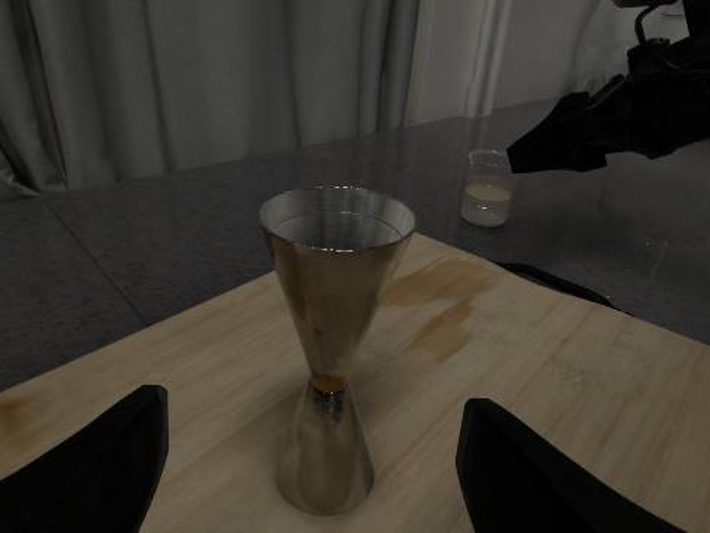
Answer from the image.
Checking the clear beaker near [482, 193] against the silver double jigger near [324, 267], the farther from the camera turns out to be the clear beaker.
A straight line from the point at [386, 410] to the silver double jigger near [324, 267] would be 0.126 m long.
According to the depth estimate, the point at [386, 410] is 0.234 m from the camera.
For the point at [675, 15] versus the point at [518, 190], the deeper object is the point at [675, 15].
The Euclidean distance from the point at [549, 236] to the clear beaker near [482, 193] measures 0.073 m.
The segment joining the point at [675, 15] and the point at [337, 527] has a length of 0.945 m.
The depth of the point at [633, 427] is 0.237 m.
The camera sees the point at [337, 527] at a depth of 0.181 m.
